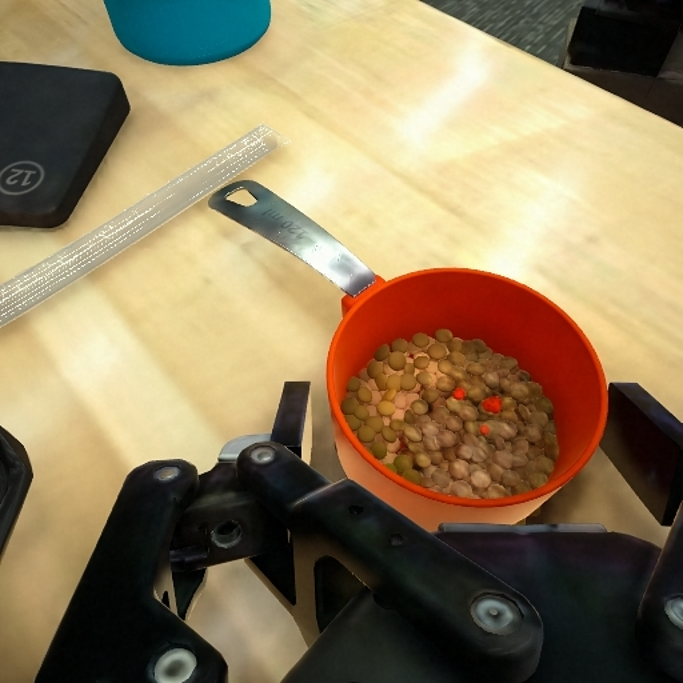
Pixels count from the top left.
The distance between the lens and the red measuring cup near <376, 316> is 165 millimeters.
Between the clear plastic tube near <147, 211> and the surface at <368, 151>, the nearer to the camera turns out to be the clear plastic tube near <147, 211>.
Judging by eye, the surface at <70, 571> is 148 millimeters from the camera.
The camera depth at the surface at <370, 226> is 223 millimeters.
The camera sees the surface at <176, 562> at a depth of 109 millimeters.
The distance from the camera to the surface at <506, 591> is 72 millimeters.
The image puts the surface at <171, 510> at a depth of 96 millimeters.
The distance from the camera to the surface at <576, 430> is 147 millimeters.
